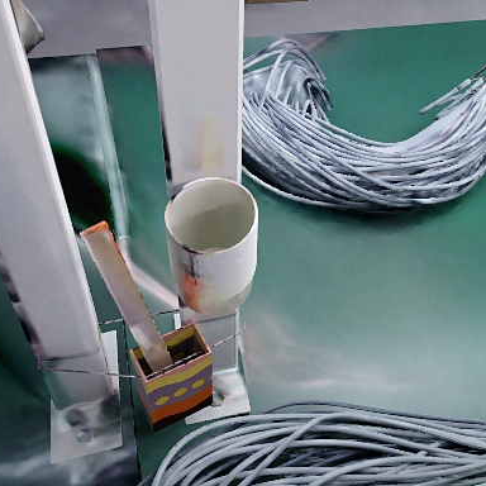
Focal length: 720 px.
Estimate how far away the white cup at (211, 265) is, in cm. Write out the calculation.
Actual span ≈ 11.6 cm
Opposite edges: (211, 177), (211, 316)
Span in the image = 316 - 177 = 139 px
Depth = focal length × actual span / span in the image = 720 × 11.6 / 139 = 60.1 cm
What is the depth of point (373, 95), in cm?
116.2
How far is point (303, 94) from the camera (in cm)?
106.5
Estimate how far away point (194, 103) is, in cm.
51.5
